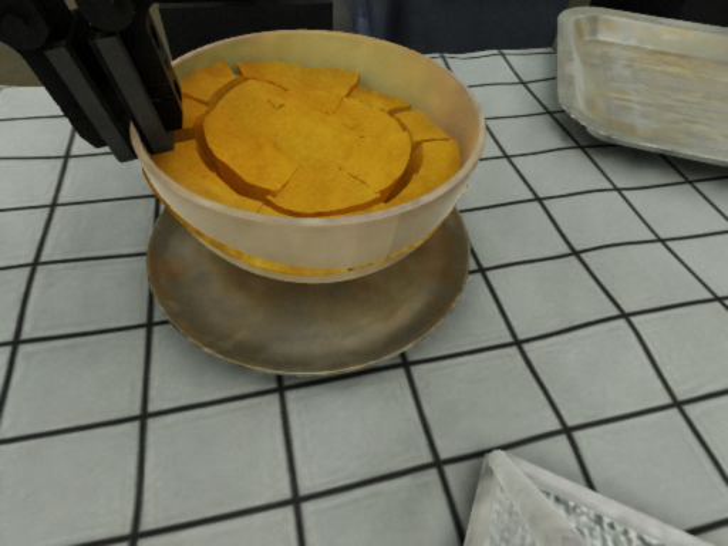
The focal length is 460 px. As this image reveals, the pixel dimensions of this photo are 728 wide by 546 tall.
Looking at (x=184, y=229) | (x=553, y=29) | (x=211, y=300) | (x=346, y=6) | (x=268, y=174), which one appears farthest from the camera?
(x=346, y=6)

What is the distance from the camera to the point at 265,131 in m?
0.16

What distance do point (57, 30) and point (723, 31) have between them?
43.3 cm

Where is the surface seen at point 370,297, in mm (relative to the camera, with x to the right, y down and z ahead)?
(3, 10, 189)

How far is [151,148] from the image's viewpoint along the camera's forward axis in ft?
0.46

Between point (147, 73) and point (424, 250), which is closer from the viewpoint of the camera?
point (147, 73)

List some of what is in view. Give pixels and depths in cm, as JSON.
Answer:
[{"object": "shallow rectangular tray", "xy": [610, 81], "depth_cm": 31.4}, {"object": "bowl", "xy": [312, 252], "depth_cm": 12.6}]

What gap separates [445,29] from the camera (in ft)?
1.55

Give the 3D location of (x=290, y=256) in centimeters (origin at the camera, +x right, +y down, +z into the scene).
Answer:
(-2.1, -0.5, 12.9)

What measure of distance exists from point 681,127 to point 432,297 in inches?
8.62

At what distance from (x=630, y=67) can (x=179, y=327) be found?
1.152ft

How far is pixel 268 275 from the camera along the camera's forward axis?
0.478 feet

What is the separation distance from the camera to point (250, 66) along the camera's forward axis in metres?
0.19

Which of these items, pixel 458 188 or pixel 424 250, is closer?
pixel 458 188

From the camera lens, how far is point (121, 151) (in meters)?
0.14

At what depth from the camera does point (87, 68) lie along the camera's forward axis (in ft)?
0.39

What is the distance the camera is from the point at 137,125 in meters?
0.13

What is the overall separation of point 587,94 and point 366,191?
233mm
